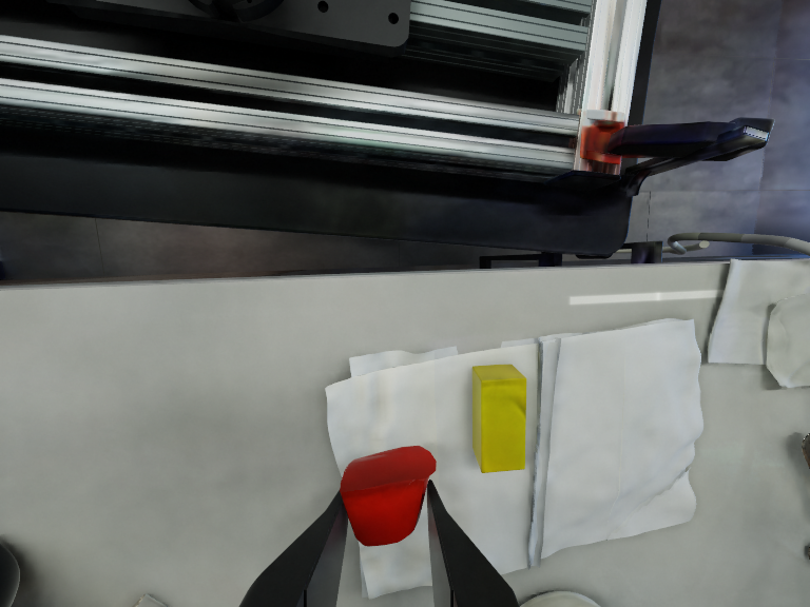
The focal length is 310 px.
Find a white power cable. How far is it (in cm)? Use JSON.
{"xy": [697, 236], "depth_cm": 32.1}
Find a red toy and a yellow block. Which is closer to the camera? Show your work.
Red toy: pixel (397, 485), depth: about 16.2 cm
Yellow block: pixel (505, 389), depth: about 19.6 cm
Depths: 16.2 < 19.6
Closer: red toy
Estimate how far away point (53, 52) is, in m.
0.175
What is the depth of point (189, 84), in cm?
18.5
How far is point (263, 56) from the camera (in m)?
0.222
